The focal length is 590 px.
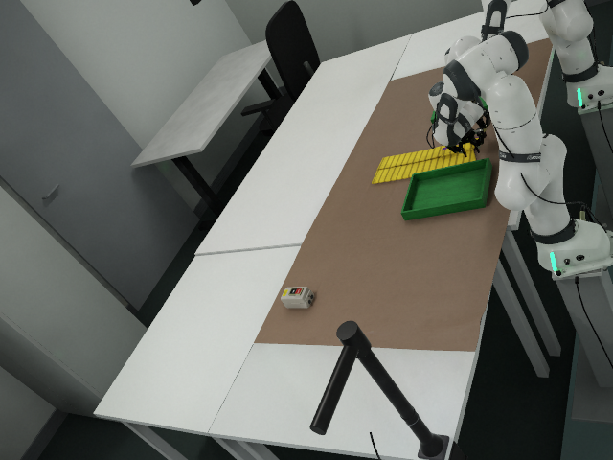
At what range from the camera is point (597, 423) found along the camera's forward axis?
2.04 m

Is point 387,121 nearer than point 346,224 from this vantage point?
No

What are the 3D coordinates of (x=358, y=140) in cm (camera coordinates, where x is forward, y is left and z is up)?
(270.9, -23.8, 40.9)

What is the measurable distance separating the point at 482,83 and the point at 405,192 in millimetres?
813

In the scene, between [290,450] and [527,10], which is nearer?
[290,450]

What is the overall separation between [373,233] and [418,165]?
0.36 meters

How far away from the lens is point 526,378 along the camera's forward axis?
2298 mm

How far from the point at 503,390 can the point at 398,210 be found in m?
0.82

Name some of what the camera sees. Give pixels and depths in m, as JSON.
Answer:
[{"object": "grey switch box", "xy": [306, 295], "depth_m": 2.042}]

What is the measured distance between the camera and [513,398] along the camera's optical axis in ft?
7.43

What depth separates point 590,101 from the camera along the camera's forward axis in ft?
7.33

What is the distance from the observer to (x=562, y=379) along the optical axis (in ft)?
7.29

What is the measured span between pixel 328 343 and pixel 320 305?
0.18 meters

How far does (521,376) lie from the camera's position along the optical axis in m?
2.31

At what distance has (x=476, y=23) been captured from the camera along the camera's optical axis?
2.98 meters

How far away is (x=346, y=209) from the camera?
2368mm

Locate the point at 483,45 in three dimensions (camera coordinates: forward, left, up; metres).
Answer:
(1.481, -0.441, 0.460)

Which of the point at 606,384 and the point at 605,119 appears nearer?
the point at 606,384
